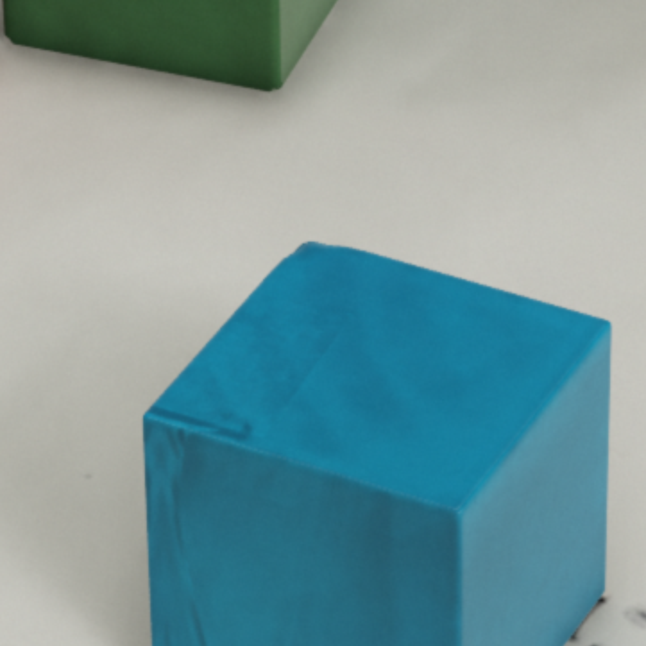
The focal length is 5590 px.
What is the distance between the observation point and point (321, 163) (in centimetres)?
91.0

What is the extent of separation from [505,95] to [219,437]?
0.561 feet

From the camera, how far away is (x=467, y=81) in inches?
36.57

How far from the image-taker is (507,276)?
88.4 centimetres

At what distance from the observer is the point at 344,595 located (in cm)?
77.4

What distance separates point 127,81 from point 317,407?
0.167 metres

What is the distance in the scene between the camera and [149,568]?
78.9 centimetres

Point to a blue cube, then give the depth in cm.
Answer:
[335, 457], 76.5 cm

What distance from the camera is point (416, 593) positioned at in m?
0.767

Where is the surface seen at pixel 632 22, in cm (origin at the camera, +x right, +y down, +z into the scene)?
(5.2, -5.0, 94.3)

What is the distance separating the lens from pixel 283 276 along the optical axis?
800mm

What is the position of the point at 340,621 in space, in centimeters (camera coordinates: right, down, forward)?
(0.2, 4.2, 77.7)

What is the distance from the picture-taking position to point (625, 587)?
32.30 inches
